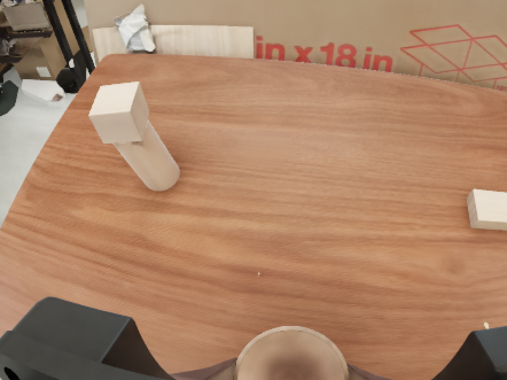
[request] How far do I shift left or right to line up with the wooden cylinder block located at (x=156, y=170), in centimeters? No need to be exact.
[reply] left: 10 centimeters
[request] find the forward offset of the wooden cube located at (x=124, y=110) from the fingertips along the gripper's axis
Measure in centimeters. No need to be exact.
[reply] about 9 centimeters
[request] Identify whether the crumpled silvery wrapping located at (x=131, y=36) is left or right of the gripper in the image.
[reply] left
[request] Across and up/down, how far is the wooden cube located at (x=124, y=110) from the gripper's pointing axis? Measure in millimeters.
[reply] left: 103 millimeters; up: 104 millimeters
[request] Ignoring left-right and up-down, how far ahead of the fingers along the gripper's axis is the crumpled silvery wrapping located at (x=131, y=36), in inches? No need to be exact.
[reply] about 11 inches
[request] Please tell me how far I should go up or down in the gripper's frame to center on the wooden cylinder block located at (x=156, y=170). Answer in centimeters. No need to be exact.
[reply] up: 5 centimeters
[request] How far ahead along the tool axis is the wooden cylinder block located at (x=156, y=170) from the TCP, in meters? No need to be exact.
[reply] about 0.13 meters
